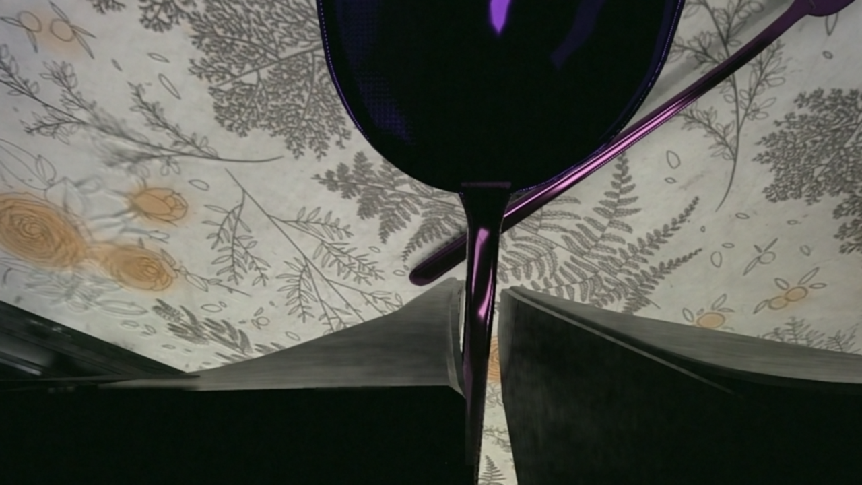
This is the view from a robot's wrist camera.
### How far from the tips of my gripper is the dark purple fork at (666, 111)?
A. 5.8 cm B. 11.6 cm
B

